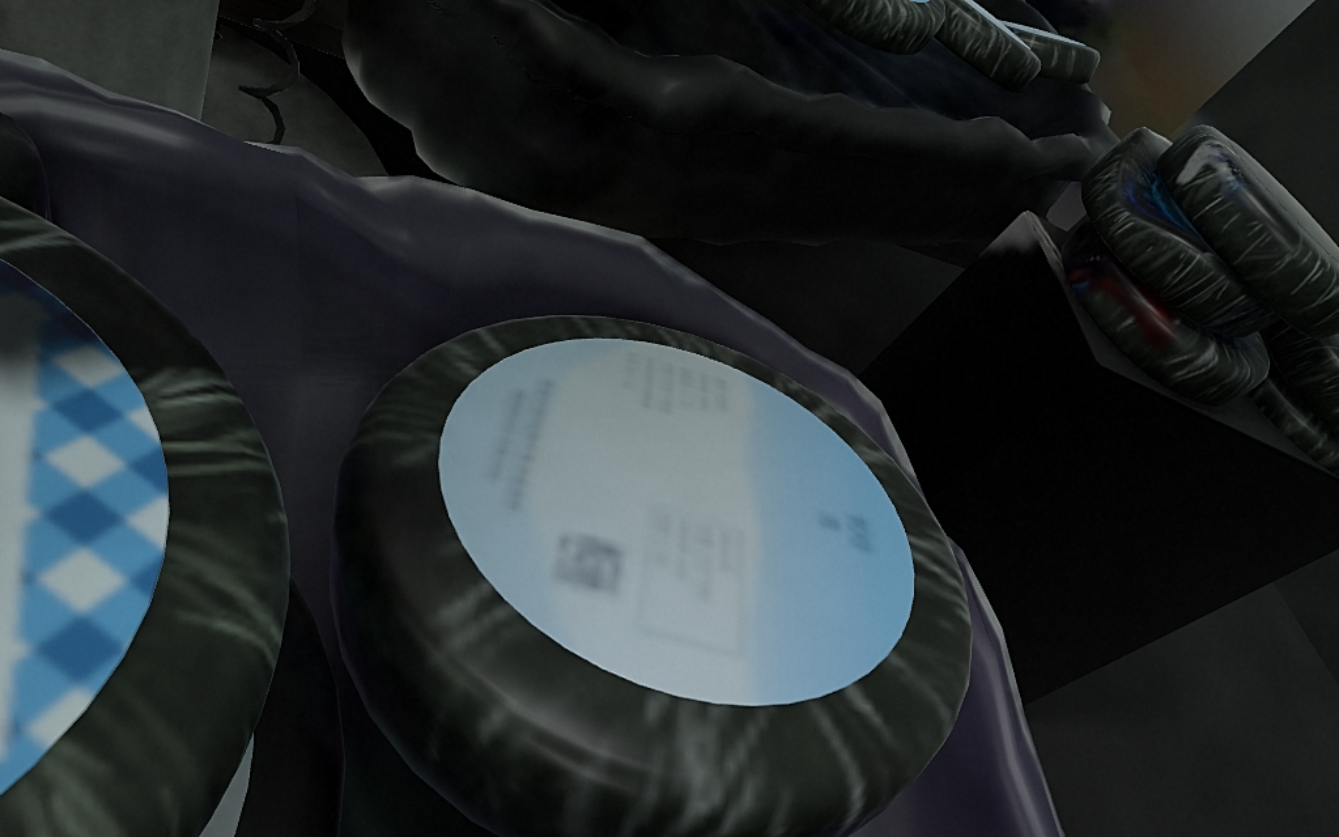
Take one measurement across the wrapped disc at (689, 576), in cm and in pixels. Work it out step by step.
Physical size ≈ 18.8 cm
Opposite edges: (329, 576), (962, 576)
Apparent size = 962 - 329 = 633 px
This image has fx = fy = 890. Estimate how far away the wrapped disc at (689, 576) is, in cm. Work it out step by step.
Depth = focal length * physical size / apparent size = 890 * 18.8 / 633 = 26.4 cm
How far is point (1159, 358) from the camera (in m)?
0.72
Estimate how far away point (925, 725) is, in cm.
23.5
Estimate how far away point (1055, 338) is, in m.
0.74
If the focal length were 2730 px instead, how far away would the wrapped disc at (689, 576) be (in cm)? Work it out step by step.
Depth = focal length * physical size / apparent size = 2730 * 18.8 / 633 = 81.1 cm
